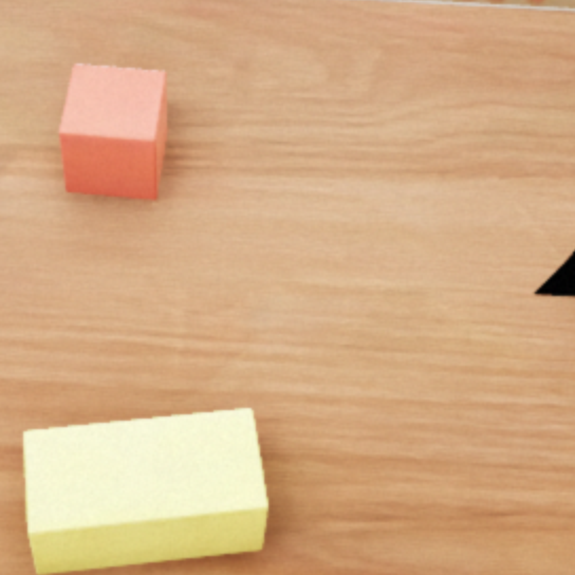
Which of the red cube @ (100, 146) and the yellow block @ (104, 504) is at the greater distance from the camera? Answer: The red cube.
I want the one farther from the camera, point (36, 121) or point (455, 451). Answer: Point (36, 121).
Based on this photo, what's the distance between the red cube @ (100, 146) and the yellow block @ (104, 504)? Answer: Around 12.0 cm.
